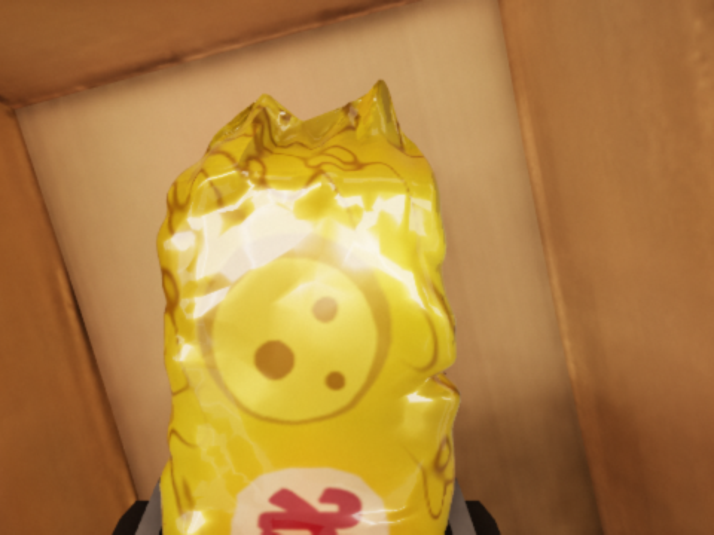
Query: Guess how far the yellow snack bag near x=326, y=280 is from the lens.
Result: The distance from the camera to the yellow snack bag near x=326, y=280 comes out to 8 cm.
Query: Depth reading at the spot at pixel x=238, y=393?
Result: The distance from the camera to the spot at pixel x=238, y=393 comes out to 8 cm.
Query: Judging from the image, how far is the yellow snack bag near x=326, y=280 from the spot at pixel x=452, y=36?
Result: The Euclidean distance from the yellow snack bag near x=326, y=280 to the spot at pixel x=452, y=36 measures 18 cm.
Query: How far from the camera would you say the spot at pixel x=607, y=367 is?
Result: The picture puts the spot at pixel x=607, y=367 at a depth of 21 cm.
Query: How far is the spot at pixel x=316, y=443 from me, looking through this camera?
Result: The depth at the spot at pixel x=316, y=443 is 9 cm.
